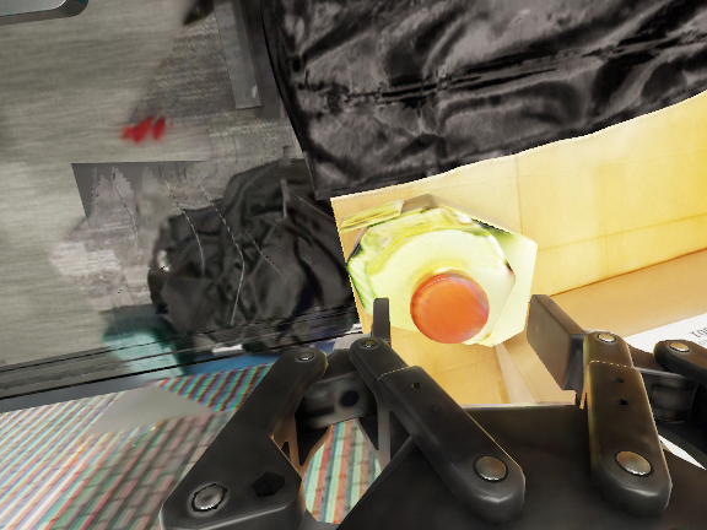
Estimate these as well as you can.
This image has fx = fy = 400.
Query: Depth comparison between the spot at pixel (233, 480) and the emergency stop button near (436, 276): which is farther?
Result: the emergency stop button near (436, 276)
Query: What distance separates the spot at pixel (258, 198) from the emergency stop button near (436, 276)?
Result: ~106 cm
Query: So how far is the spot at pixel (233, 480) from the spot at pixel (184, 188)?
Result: ~125 cm
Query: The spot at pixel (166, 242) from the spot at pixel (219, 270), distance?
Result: ~17 cm
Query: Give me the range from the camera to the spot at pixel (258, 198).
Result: ~119 cm
